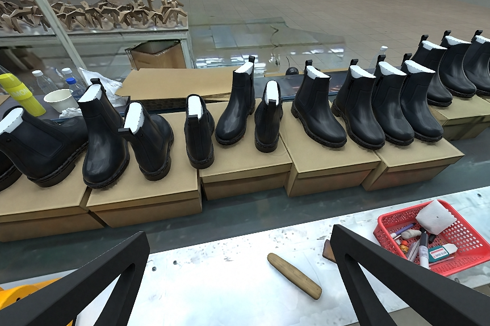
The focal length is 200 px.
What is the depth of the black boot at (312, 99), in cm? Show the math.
True size ≈ 24.3 cm
Edges: (304, 69), (324, 145)
Size in pixels = √((324 − 304)² + (145 − 69)²) = 79 px
Distance = focal length × true size / size in pixels = 200 × 24.3 / 79 = 61.5 cm
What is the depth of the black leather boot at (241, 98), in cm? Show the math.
True size ≈ 29.2 cm
Edges: (227, 145), (254, 56)
Size in pixels = √((254 − 227)² + (145 − 56)²) = 93 px
Distance = focal length × true size / size in pixels = 200 × 29.2 / 93 = 62.8 cm
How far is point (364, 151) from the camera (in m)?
0.583
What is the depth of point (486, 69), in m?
0.802
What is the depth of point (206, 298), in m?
0.434
